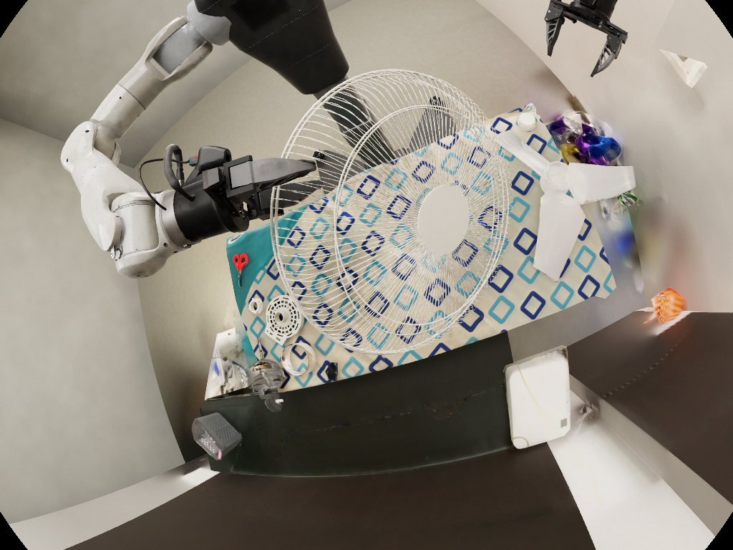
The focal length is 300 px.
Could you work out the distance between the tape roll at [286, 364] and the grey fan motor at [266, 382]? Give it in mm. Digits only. 73
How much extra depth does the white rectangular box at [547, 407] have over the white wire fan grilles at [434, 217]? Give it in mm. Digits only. 195
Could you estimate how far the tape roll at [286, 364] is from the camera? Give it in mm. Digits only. 713
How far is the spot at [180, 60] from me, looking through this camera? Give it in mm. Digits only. 410
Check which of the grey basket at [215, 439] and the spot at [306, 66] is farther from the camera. grey basket at [215, 439]
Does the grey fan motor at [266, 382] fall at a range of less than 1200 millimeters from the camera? yes
